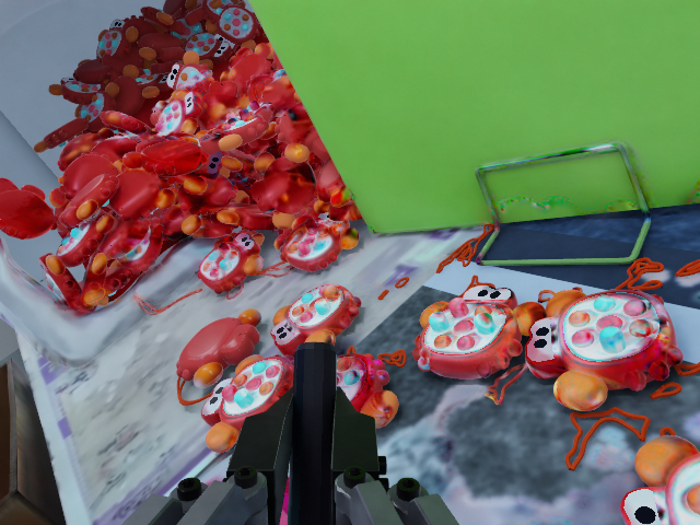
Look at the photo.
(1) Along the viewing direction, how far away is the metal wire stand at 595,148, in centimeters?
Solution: 48.6 cm
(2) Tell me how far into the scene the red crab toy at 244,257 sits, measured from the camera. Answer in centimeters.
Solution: 79.1 cm
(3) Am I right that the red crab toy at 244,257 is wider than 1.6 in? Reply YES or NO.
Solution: YES
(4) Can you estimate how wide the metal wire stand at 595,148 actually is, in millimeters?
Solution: 104 mm
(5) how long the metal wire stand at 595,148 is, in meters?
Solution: 0.151 m
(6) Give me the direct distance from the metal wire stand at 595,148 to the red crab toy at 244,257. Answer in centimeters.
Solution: 48.6 cm
